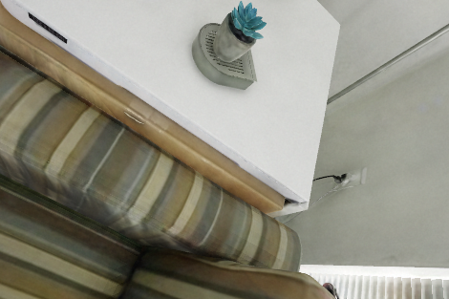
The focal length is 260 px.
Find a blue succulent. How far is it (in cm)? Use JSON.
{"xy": [244, 26], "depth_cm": 40.5}
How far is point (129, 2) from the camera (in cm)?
42.3
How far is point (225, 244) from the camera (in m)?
0.452
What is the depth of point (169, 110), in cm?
41.9
